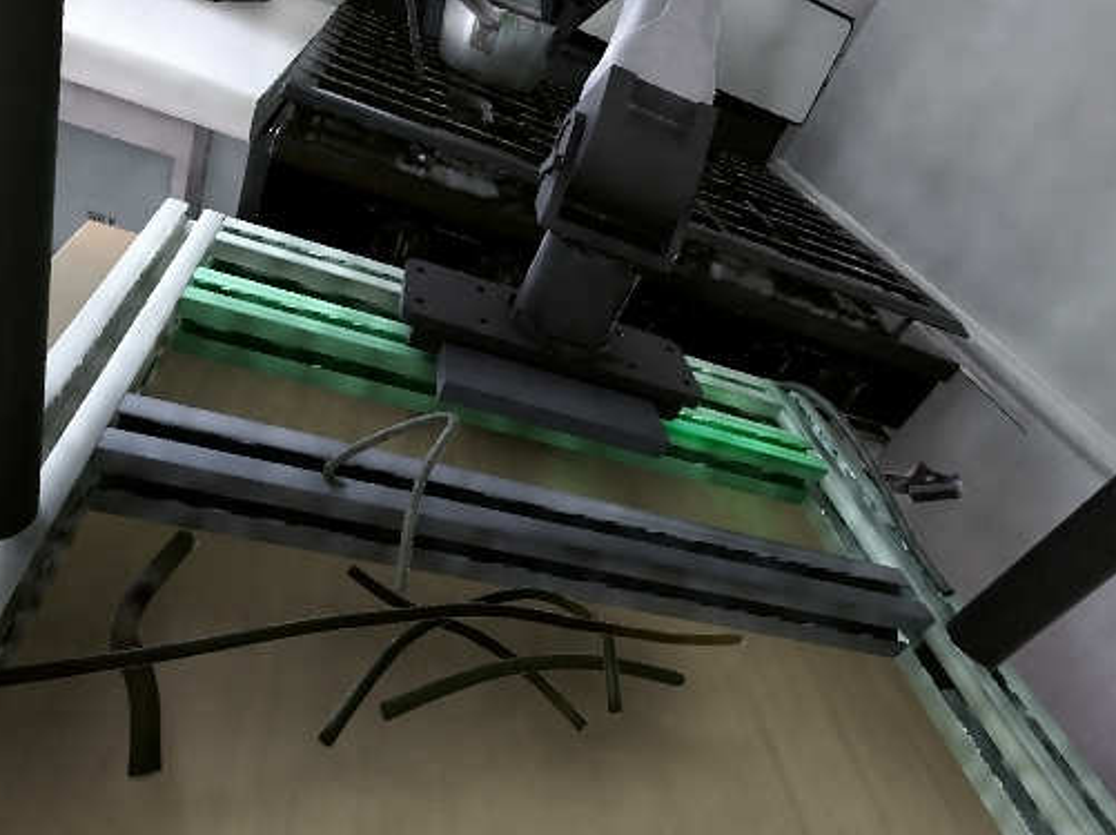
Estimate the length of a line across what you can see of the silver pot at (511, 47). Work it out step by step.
Actual size ≈ 13.6 cm
Edge pixels: (443, 13), (547, 64)
Apparent size = sqrt((547 - 443)^2 + (64 - 13)^2) = 116 px
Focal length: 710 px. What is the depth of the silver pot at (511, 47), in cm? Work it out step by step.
Depth = focal length * actual size / apparent size = 710 * 13.6 / 116 = 83.2 cm
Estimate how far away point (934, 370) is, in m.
0.779
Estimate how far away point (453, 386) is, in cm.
38.3
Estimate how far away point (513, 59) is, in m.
0.819
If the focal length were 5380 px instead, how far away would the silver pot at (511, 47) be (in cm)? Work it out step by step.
Depth = focal length * actual size / apparent size = 5380 * 13.6 / 116 = 630.8 cm
